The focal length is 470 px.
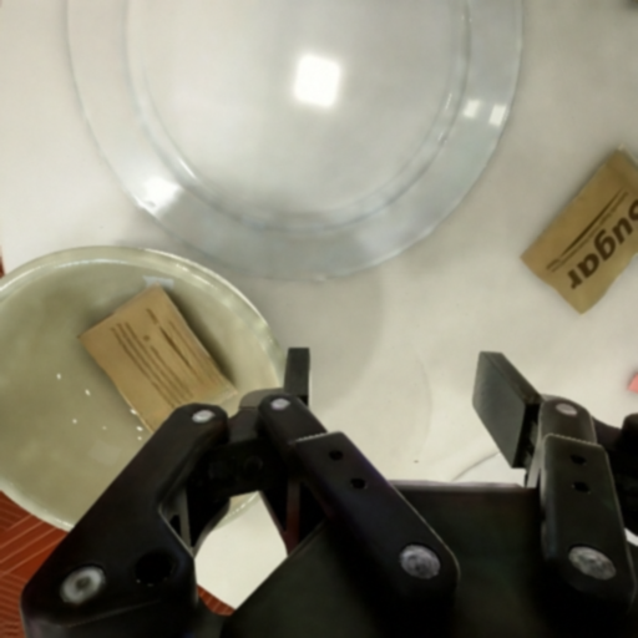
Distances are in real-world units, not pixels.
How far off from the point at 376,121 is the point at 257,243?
0.246 ft

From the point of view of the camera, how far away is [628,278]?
0.24 metres

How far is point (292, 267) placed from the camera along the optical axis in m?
0.23

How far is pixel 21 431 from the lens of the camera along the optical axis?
0.676ft

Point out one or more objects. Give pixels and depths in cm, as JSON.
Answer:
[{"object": "brown sugar packet", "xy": [611, 227], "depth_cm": 22.1}]

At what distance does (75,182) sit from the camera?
0.21 m

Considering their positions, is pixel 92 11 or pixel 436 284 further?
pixel 436 284

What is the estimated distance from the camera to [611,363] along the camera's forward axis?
0.837 ft

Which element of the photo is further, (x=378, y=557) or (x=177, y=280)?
(x=177, y=280)

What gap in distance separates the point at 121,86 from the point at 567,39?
0.19 metres

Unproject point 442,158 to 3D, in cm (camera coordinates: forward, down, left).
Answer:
(21.1, -7.1, -5.5)

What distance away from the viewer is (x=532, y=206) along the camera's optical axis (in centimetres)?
22.5

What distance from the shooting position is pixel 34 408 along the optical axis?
21.4cm

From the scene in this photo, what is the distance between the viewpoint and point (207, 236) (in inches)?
8.70

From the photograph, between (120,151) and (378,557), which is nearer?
(378,557)

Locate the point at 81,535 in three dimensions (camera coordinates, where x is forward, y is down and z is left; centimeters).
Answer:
(7.7, 3.5, 3.8)

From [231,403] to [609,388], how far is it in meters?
0.21

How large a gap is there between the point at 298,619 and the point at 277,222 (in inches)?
6.74
